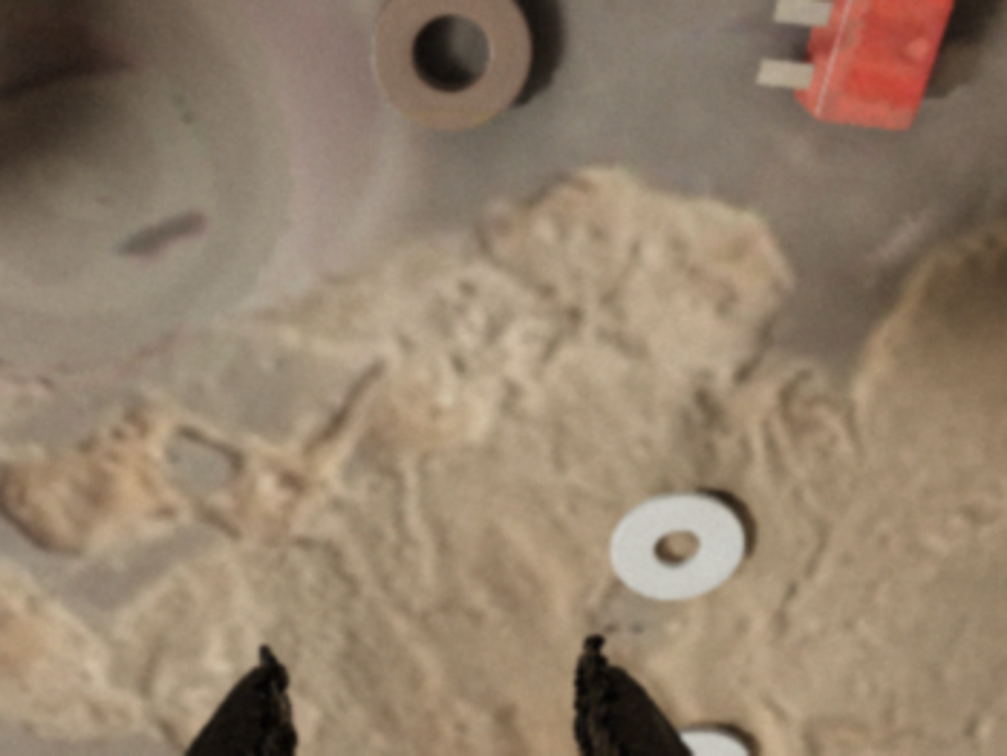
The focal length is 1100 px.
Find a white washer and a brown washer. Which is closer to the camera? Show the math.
White washer: at (647, 567), depth ≈ 21.4 cm
Brown washer: at (500, 12), depth ≈ 16.2 cm
Depths: 16.2 < 21.4
Answer: brown washer
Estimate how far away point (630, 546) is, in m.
0.21
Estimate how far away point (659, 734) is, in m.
0.12
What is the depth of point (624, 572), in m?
0.21
